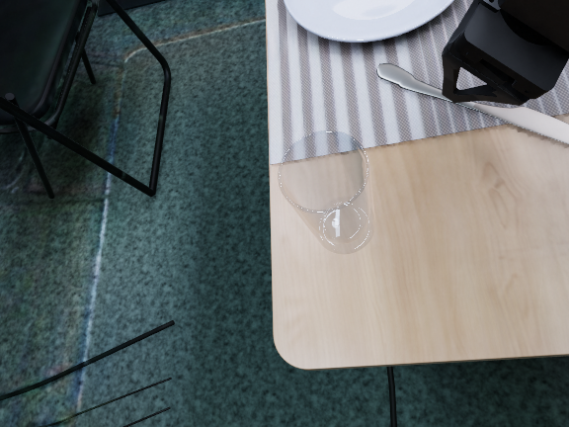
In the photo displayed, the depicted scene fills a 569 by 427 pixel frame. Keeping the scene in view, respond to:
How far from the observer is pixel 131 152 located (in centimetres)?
146.5

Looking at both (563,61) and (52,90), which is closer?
(563,61)

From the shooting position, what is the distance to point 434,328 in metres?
0.352

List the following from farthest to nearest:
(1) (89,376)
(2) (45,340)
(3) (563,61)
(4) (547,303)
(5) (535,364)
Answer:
(2) (45,340) > (1) (89,376) > (5) (535,364) > (4) (547,303) > (3) (563,61)

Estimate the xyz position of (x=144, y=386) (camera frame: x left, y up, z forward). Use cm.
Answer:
(35.7, -44.3, 115.0)

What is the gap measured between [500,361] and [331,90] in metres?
0.788

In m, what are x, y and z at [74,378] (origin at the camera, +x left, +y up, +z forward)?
(0.565, -0.443, 1.211)

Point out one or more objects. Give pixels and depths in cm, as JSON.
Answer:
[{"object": "silver table knife", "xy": [562, 134], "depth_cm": 38.0}]

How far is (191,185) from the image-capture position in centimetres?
135.3

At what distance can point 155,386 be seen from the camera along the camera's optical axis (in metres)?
1.143

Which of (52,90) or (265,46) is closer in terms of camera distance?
(52,90)

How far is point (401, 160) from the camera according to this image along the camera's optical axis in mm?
413

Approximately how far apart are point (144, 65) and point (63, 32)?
0.471 m

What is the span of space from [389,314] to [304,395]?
75.8 cm

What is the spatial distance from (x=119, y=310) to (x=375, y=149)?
1.048 m

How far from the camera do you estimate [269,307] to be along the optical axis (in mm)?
1144

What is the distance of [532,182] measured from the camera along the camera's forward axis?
1.229 feet

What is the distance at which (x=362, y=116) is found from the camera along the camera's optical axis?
440mm
